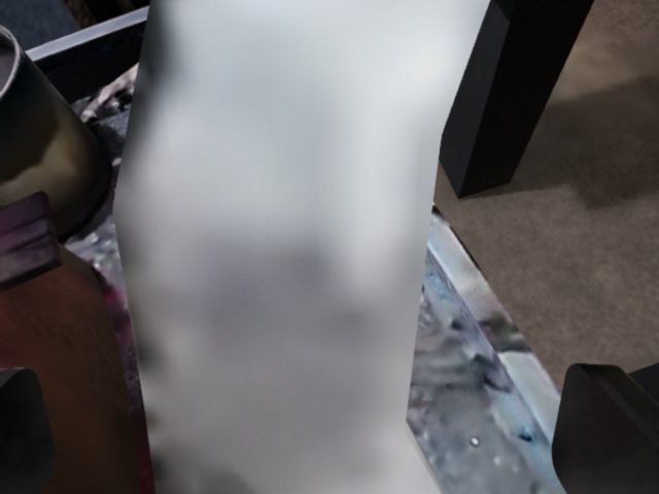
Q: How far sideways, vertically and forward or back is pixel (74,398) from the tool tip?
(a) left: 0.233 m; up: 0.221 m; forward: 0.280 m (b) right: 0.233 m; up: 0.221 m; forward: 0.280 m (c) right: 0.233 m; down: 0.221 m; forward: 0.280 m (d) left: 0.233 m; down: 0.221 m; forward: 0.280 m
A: (d) left: 0.233 m; down: 0.221 m; forward: 0.280 m
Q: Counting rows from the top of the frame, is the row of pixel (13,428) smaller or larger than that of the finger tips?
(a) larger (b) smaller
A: (a) larger
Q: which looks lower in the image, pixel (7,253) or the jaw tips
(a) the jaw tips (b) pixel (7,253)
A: (a) the jaw tips
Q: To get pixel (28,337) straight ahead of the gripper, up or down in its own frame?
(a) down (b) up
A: (a) down
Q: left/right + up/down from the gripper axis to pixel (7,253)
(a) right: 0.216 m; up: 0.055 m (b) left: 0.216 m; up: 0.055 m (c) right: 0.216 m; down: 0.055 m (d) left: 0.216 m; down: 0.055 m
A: (d) left: 0.216 m; down: 0.055 m
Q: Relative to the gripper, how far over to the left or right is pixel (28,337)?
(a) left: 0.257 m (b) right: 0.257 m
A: (a) left: 0.257 m
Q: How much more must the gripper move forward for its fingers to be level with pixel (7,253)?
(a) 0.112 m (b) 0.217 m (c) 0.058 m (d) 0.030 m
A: (b) 0.217 m
